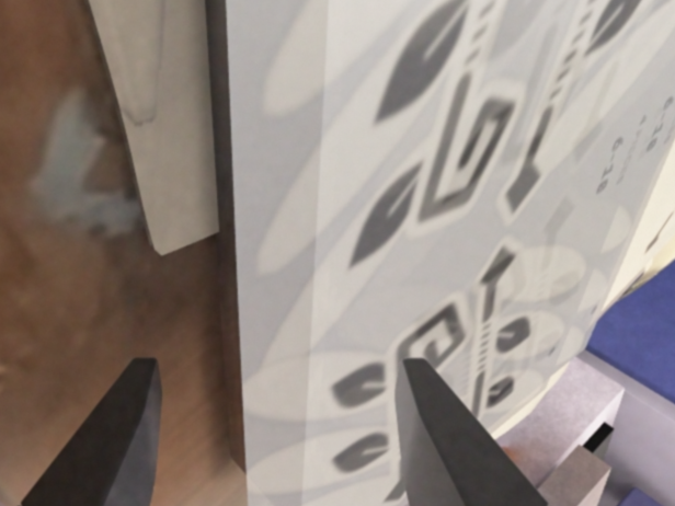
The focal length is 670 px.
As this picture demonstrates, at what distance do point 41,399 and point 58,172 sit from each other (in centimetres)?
5.6

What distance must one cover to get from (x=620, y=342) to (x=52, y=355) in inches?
47.09

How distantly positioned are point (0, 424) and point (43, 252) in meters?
0.044

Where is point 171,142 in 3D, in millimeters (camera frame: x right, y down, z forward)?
(-34, -22, 133)

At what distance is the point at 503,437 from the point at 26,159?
1.125 meters

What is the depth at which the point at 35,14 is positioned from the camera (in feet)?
0.343

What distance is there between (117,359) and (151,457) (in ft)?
0.184

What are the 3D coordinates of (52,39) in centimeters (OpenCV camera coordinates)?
(-4.8, -3.6, 10.8)

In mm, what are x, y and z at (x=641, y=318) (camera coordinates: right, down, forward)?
(523, 115, 1221)

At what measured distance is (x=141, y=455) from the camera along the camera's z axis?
99mm

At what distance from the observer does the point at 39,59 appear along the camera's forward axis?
10.8 cm

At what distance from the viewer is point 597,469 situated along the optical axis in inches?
39.52

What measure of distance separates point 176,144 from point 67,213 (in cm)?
2.6

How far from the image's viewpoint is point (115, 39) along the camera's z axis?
0.114 metres

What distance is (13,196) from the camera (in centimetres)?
11.6

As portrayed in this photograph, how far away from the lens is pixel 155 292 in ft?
0.504

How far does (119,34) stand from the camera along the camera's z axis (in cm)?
11.4

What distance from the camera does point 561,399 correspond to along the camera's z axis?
3.833 feet
